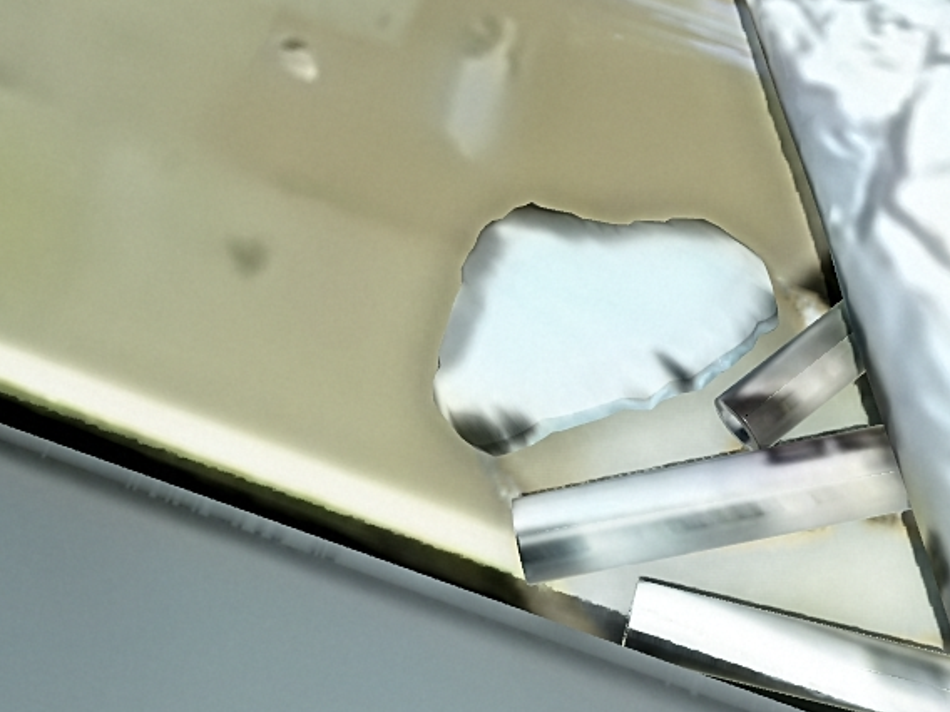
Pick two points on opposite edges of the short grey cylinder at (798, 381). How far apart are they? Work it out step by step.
Physical size ≈ 1.4 cm
Edge pixels: (775, 352), (819, 408)
Size in pixels = √((819 - 775)² + (408 - 352)²) = 71 px
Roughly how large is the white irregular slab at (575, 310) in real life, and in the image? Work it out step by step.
Physical size ≈ 6.6 cm
Edge pixels: (438, 353), (755, 254)
Size in pixels = √((755 - 438)² + (353 - 254)²) = 332 px
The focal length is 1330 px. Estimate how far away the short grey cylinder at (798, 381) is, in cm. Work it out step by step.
Depth = focal length × physical size / size in pixels = 1330 × 1.4 / 71 = 26.2 cm
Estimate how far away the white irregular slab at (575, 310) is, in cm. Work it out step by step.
Depth = focal length × physical size / size in pixels = 1330 × 6.6 / 332 = 26.4 cm
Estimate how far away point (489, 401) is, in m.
0.254
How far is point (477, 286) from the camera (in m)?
0.262
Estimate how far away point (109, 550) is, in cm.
22.2
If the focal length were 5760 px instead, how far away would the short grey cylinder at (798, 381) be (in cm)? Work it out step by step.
Depth = focal length × physical size / size in pixels = 5760 × 1.4 / 71 = 113.6 cm
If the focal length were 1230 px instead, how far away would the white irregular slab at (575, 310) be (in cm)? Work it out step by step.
Depth = focal length × physical size / size in pixels = 1230 × 6.6 / 332 = 24.5 cm
